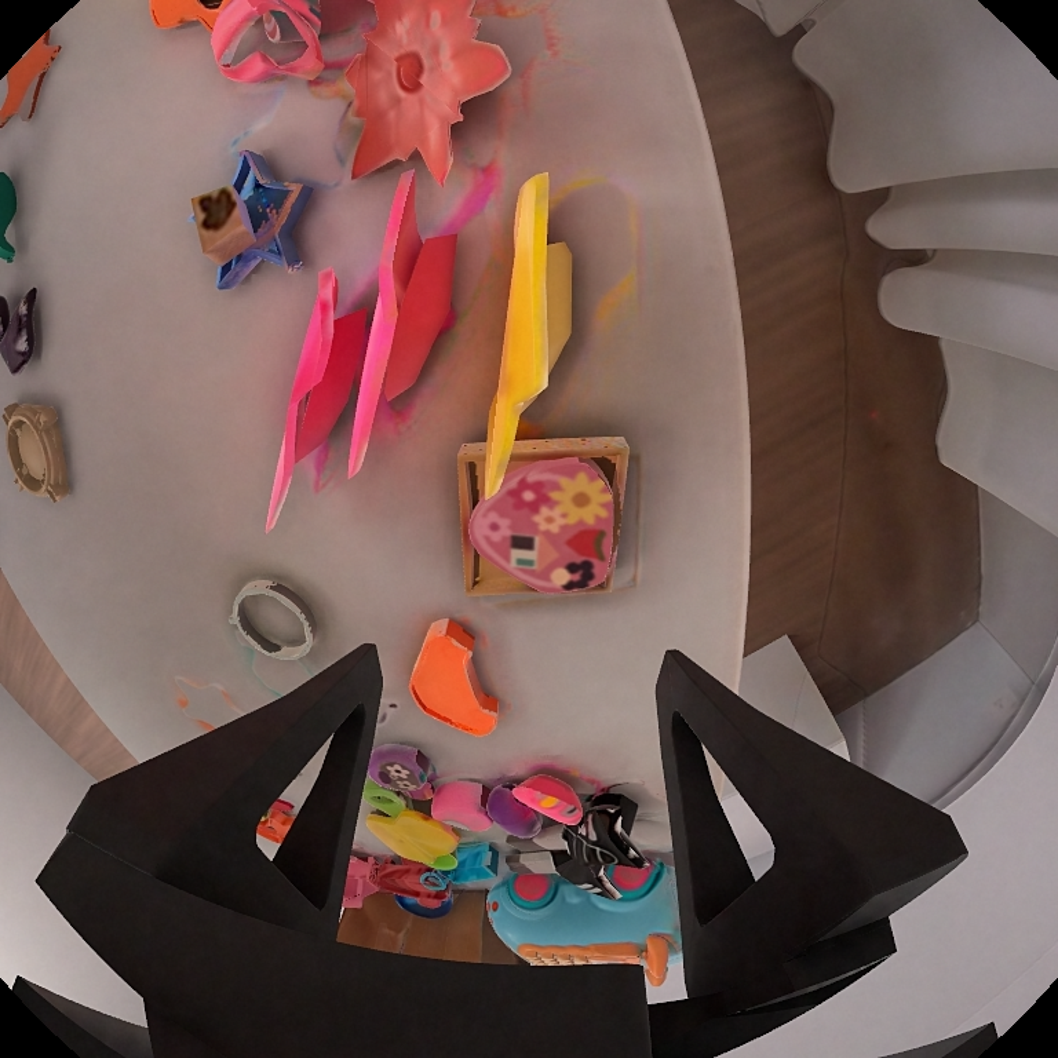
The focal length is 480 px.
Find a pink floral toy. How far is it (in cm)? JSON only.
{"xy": [564, 547], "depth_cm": 15.9}
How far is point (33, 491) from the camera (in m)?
0.16
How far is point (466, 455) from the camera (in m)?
0.15
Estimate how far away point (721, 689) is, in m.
0.08
